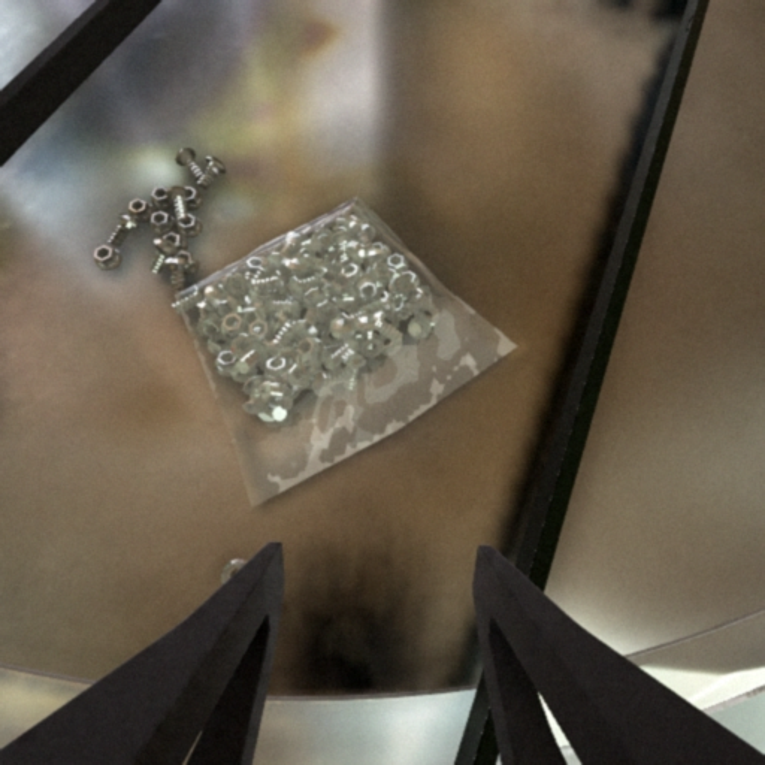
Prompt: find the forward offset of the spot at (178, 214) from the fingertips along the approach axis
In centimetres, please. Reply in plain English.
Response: That'd be 13.2 centimeters.

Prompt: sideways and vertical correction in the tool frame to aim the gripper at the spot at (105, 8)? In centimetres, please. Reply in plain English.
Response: To line the gripper up with the spot at (105, 8) in its own frame, it should move 13.5 centimeters left and 16.8 centimeters up.

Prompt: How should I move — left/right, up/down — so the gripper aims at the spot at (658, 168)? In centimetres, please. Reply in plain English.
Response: 13.2 centimeters right and 9.4 centimeters up to line up with the spot at (658, 168).

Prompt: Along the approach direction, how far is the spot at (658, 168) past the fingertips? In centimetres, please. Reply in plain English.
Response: Something like 14.8 centimeters.

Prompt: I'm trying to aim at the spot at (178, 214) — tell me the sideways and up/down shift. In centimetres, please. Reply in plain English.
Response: Shift it 9.0 centimeters left and 7.4 centimeters up.

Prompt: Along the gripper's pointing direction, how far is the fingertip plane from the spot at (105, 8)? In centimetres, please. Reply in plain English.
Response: The spot at (105, 8): 19.3 centimeters.

